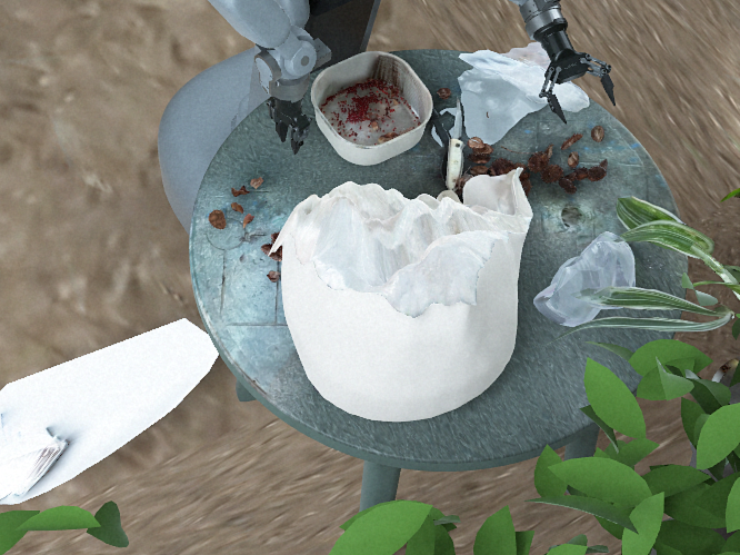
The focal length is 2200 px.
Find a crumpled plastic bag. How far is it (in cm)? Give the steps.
Pixel: (617, 268)
Edges: (556, 322), (631, 248)
Apparent size = √((631 - 556)² + (322 - 248)²) = 105 px
True size ≈ 19.1 cm
Distance from the camera = focal length × true size / apparent size = 2200 × 19.1 / 105 = 400.2 cm
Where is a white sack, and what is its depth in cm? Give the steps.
Pixel: (402, 286)
Edges: (284, 309), (517, 289)
Apparent size = √((517 - 284)² + (309 - 289)²) = 234 px
True size ≈ 41.6 cm
Distance from the camera = focal length × true size / apparent size = 2200 × 41.6 / 234 = 391.1 cm
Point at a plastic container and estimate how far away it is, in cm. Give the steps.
Pixel: (410, 112)
Edges: (322, 131), (422, 81)
Apparent size = √((422 - 322)² + (131 - 81)²) = 112 px
True size ≈ 21.6 cm
Distance from the camera = focal length × true size / apparent size = 2200 × 21.6 / 112 = 424.3 cm
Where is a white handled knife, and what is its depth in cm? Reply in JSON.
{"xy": [451, 176], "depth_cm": 421.2}
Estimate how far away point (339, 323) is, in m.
3.73
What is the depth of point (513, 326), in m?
3.90
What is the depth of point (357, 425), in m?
3.93
